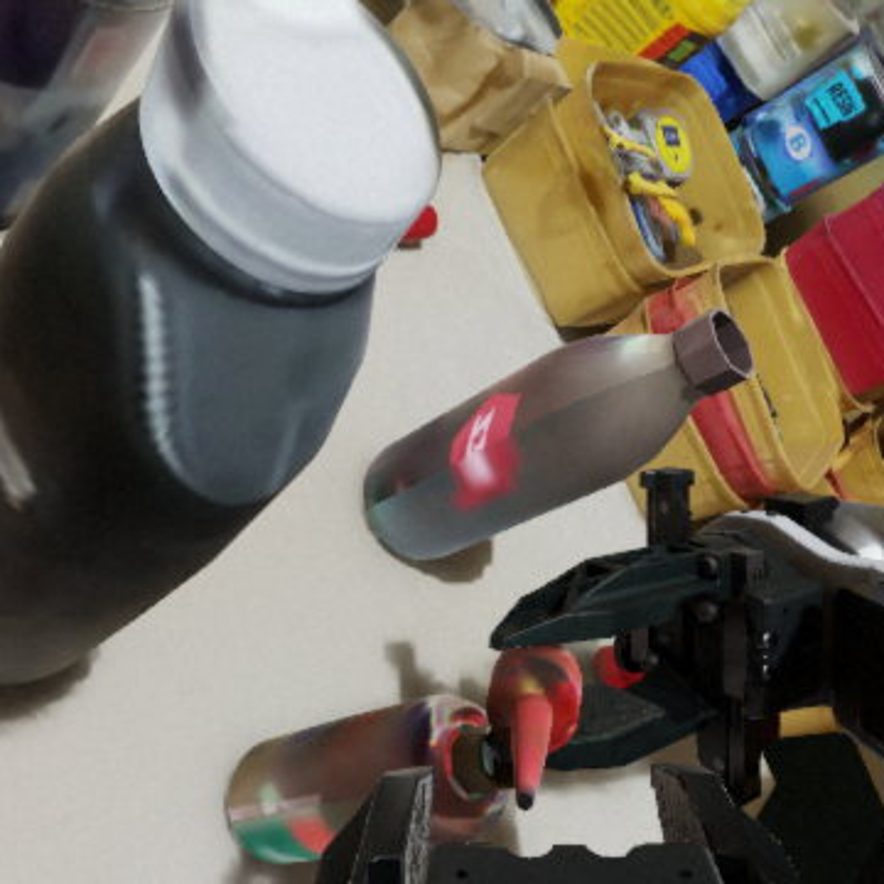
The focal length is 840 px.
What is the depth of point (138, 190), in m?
0.13
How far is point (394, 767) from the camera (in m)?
0.25
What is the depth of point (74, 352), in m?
0.14
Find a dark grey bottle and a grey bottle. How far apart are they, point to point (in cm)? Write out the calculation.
Dark grey bottle: at (38, 457), depth ≈ 15.8 cm
Grey bottle: at (585, 406), depth ≈ 32.9 cm
Offset in the image plane ≈ 12.0 cm
Depth offset = 32.9 − 15.8 = 17.1 cm
Total distance = √(offset in the image plane² + depth offset²) = √(12.0² + 17.1²) = 20.9 cm
